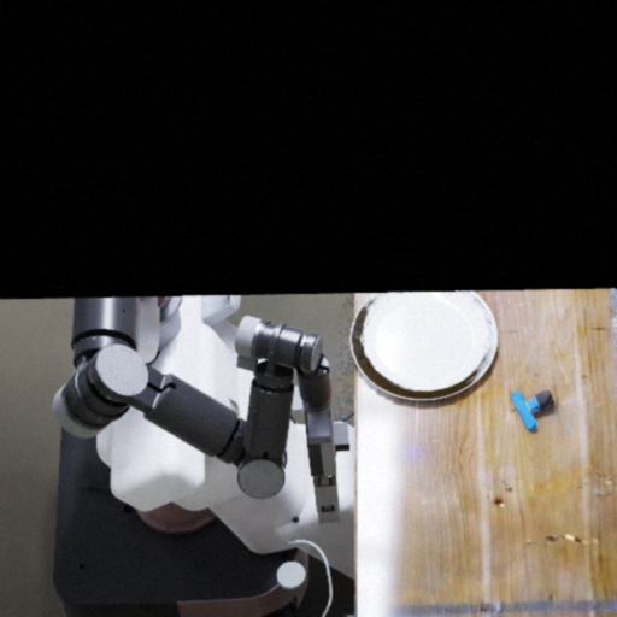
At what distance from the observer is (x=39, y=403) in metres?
5.33

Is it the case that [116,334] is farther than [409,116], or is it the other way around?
[116,334]

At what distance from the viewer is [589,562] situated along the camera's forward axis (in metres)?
4.07

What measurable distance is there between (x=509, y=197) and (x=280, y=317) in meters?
2.88

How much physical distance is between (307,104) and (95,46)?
252 mm

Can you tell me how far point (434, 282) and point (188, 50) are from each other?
0.40m

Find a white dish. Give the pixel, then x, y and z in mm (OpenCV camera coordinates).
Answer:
[442, 363], at (238, 97, 4299)

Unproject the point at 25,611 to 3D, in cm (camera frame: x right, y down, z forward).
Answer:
(-58.8, 63.0, 505.4)

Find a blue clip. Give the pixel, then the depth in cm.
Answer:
(533,405), 422.1 cm

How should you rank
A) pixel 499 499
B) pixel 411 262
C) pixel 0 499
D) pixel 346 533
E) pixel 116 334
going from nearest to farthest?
pixel 411 262
pixel 116 334
pixel 499 499
pixel 346 533
pixel 0 499

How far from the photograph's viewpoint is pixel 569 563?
407.4cm

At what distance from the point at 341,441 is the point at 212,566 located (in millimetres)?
1018

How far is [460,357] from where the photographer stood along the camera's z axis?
4.30 metres

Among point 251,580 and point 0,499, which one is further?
point 0,499

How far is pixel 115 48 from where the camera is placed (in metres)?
2.68

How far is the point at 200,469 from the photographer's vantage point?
425.2cm

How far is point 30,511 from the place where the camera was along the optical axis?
16.998 ft

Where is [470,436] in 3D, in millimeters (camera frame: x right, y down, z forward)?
(281, 223, 4218)

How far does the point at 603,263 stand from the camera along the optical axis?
249.4 centimetres
